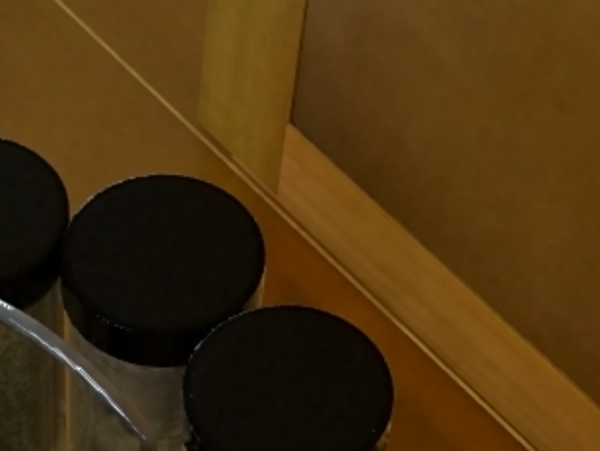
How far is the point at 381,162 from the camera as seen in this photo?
2.474ft

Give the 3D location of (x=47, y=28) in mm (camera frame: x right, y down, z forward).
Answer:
(-94, -74, 863)

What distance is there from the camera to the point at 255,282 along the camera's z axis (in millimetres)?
501

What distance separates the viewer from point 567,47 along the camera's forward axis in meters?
0.648

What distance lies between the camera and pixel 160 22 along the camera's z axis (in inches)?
34.19

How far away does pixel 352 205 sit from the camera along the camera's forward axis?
2.551ft

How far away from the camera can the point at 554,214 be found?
0.691 metres

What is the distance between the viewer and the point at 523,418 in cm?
75.4

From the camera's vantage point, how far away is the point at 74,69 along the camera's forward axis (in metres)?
0.851

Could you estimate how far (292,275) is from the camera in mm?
797
